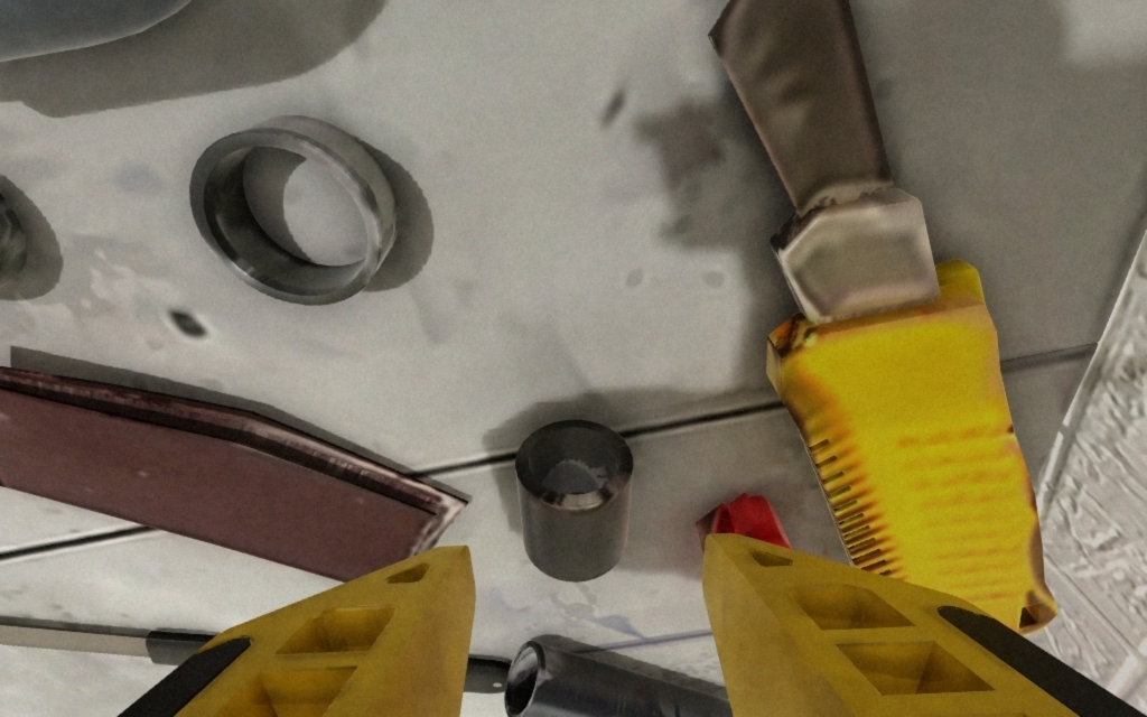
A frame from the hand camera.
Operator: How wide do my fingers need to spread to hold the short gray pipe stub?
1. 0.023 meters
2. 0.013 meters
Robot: 1.
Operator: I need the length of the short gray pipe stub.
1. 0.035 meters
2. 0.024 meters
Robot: 1.
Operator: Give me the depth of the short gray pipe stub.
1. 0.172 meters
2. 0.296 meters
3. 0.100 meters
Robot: 3.
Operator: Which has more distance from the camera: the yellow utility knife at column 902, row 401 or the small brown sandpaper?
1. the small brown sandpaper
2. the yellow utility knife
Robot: 1.
